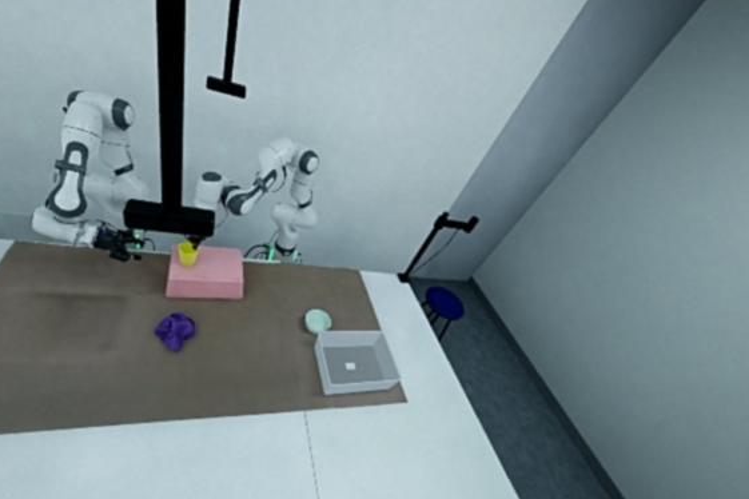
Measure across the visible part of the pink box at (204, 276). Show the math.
Actual size ≈ 24.1 cm
Edge pixels: (204, 297), (205, 246)
Apparent size = √((205 - 204)² + (297 - 246)²) = 51 px
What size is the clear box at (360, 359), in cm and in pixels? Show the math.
Actual size ≈ 33.7 cm
Edge pixels: (318, 363), (393, 356)
Apparent size = √((393 - 318)² + (363 - 356)²) = 75 px
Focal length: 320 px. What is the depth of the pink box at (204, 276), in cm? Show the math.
Distance from the camera = focal length × actual size / apparent size = 320 × 24.1 / 51 = 151.2 cm
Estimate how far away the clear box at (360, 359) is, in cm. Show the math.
Distance from the camera = focal length × actual size / apparent size = 320 × 33.7 / 75 = 143.8 cm
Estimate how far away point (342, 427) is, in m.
1.210
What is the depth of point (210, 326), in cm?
133.7
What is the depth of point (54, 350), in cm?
108.7
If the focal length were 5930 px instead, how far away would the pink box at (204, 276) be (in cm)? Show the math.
Distance from the camera = focal length × actual size / apparent size = 5930 × 24.1 / 51 = 2802.2 cm
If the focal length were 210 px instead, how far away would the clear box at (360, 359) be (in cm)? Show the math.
Distance from the camera = focal length × actual size / apparent size = 210 × 33.7 / 75 = 94.4 cm
